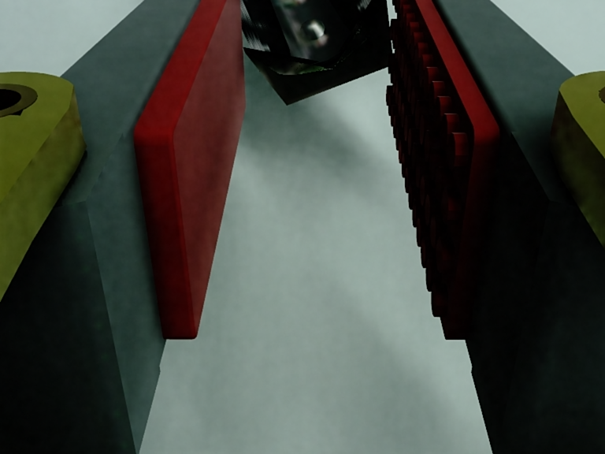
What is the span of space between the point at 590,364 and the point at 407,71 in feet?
0.153

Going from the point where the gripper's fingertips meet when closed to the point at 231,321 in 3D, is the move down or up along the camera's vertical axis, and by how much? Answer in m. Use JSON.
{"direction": "down", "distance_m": 0.042}

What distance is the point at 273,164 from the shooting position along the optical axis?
0.128m

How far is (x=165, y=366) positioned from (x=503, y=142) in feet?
0.245

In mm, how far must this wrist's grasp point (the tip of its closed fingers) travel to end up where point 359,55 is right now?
9

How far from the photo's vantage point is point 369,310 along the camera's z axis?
115 millimetres

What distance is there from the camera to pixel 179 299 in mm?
62

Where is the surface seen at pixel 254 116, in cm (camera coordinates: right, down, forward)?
(-0.9, -2.1, 13.3)

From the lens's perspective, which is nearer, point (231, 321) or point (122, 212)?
point (122, 212)

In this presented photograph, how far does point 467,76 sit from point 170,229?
30 millimetres

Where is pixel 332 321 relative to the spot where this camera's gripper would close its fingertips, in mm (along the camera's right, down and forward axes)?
(3, 42, 10)

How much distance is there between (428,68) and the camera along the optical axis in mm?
69

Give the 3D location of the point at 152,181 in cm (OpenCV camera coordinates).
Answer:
(-1.2, -0.4, 5.6)

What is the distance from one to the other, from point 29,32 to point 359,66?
7.4cm

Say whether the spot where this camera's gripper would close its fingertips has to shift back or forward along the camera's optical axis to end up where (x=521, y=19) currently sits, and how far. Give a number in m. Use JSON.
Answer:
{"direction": "forward", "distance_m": 0.039}

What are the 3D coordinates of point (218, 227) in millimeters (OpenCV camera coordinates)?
(-10, 0, 80)

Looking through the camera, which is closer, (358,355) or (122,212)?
(122,212)

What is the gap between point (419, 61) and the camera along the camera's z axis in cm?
7.5

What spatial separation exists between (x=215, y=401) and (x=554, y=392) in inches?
2.69

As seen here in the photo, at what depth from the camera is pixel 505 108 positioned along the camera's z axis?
0.054 meters

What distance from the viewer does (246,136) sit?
13.1cm

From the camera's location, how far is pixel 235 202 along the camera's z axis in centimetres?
12.4

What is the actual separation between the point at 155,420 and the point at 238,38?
0.192 feet

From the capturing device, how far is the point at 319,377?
0.360 ft

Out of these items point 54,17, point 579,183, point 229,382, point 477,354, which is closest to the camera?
point 579,183

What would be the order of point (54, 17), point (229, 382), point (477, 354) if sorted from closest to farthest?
point (477, 354) < point (229, 382) < point (54, 17)

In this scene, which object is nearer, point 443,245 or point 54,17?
point 443,245
